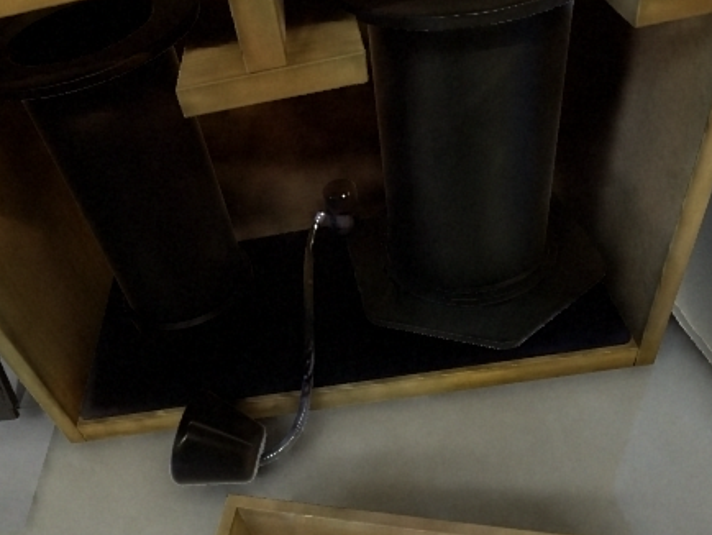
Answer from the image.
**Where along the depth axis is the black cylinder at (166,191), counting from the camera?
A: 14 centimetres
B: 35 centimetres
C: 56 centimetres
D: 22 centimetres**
D

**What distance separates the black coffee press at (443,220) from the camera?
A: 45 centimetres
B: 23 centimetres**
B

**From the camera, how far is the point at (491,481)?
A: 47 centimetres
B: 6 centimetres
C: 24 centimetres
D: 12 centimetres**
C

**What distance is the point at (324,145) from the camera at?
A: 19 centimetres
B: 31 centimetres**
B

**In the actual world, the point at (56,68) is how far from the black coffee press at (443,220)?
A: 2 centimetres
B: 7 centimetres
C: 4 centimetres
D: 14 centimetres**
D

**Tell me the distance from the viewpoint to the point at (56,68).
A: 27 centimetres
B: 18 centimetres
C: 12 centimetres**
B

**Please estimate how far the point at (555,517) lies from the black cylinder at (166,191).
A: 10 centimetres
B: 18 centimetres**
B

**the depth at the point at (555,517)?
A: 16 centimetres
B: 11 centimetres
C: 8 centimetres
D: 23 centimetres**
D

